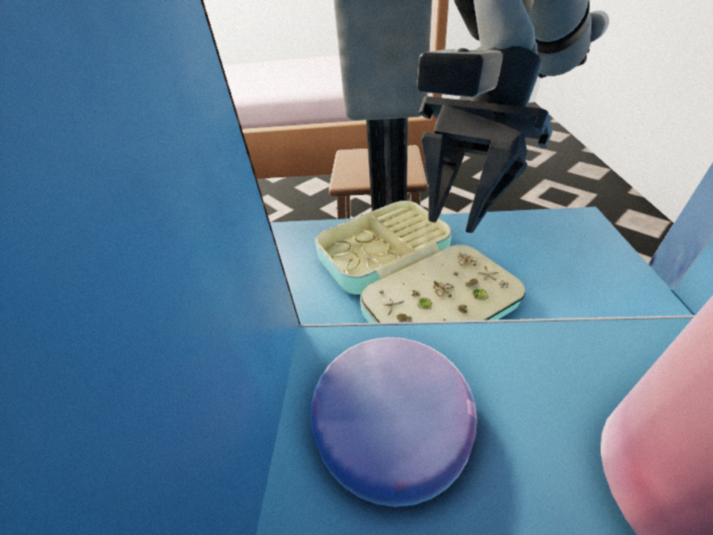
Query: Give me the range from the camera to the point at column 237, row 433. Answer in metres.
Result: Around 0.060 m
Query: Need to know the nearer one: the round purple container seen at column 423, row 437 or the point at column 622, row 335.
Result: The round purple container seen at column 423, row 437
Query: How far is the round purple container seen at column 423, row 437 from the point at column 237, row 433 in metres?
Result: Around 0.035 m
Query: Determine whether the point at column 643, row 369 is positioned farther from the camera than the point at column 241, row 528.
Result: Yes
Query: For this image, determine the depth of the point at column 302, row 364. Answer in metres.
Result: Around 0.095 m
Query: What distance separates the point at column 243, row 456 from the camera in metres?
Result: Around 0.062 m
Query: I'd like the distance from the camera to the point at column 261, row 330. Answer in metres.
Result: Around 0.074 m
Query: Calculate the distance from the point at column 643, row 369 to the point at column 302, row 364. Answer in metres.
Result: Around 0.087 m
